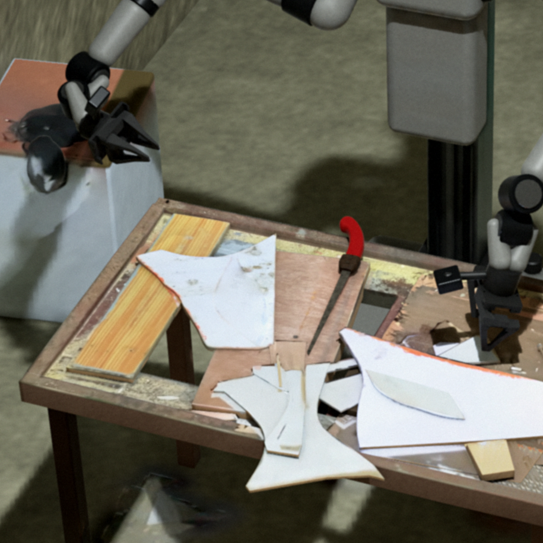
Depth to the spot at (208,243), please. Measure in m. Answer in a sentence.
Answer: Its depth is about 4.34 m.
What's the camera's distance to the pale yellow wood block seen at (488,464)? Measure in m. Answer in a sentence.
Answer: That's 3.83 m.
In three-dimensional space, how far apart are the spot at (267,282) and the pale yellow wood block seen at (488,464)? Measure in m. Answer in a sentence.
Answer: I'd say 0.60 m.
depth of the tan-edged white scrap seen at (283,442)
Measure in m. Tell me briefly.
Answer: Maybe 3.88 m.
